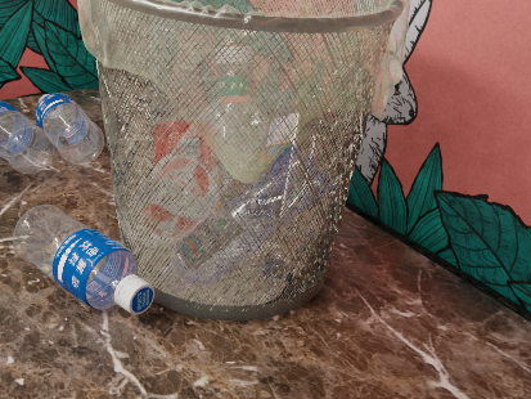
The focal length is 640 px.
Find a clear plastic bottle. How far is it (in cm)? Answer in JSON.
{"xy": [104, 261], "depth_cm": 57.0}
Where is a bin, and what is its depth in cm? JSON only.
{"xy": [322, 251], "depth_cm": 61.5}
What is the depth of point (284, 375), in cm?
54.7
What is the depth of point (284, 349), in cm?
57.5
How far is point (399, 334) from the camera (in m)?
0.607
